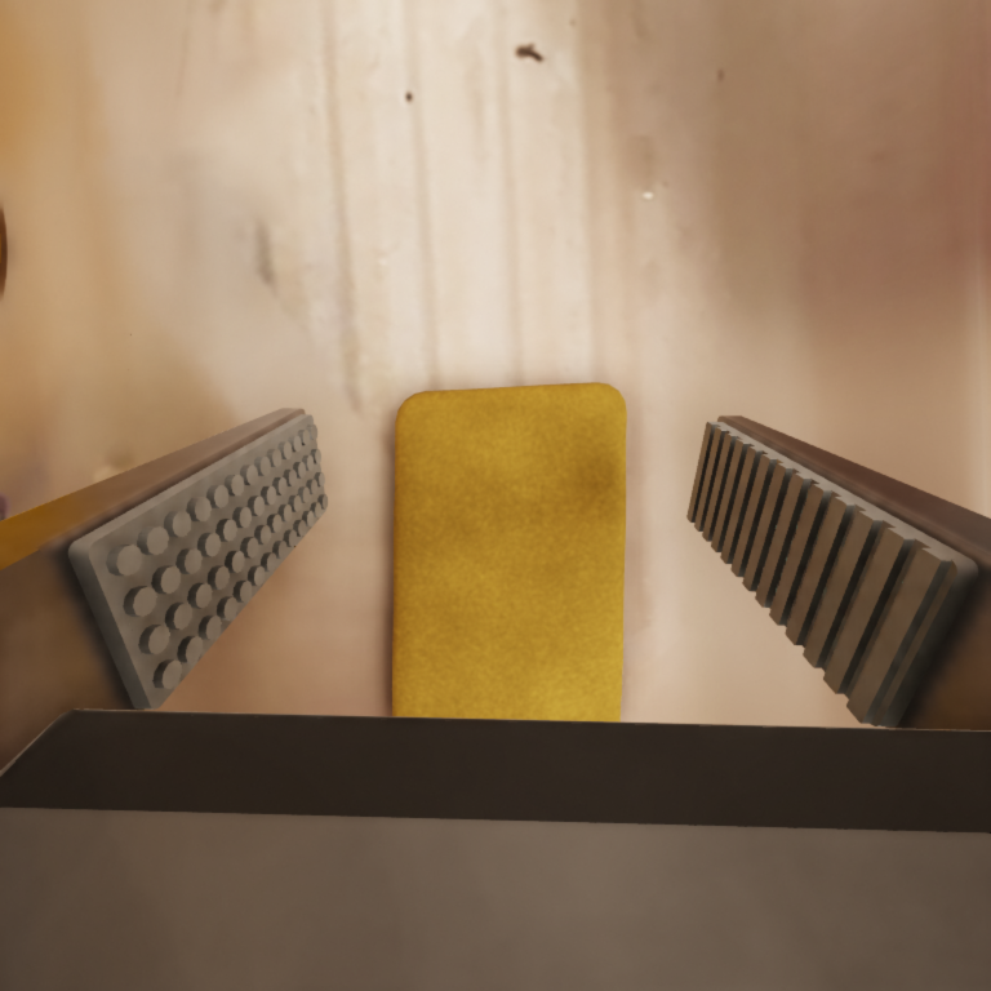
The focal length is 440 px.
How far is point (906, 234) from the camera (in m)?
0.123
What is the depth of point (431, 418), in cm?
12.8
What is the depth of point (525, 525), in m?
0.129
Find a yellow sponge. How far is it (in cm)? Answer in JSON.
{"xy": [500, 598], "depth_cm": 13.0}
